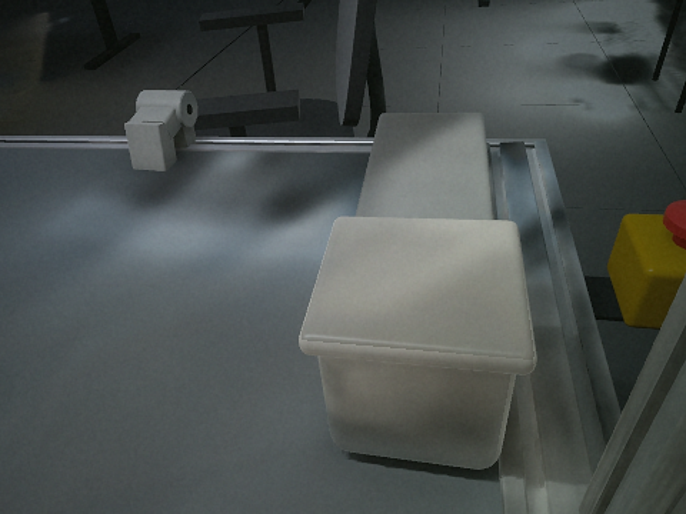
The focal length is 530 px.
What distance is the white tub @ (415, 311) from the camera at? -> Roughly 0.223 metres.
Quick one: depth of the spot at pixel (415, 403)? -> Roughly 0.235 metres.
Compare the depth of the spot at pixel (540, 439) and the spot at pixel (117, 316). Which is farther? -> The spot at pixel (117, 316).
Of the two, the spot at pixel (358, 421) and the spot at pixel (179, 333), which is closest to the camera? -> The spot at pixel (358, 421).
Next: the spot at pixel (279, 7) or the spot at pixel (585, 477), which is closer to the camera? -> The spot at pixel (585, 477).
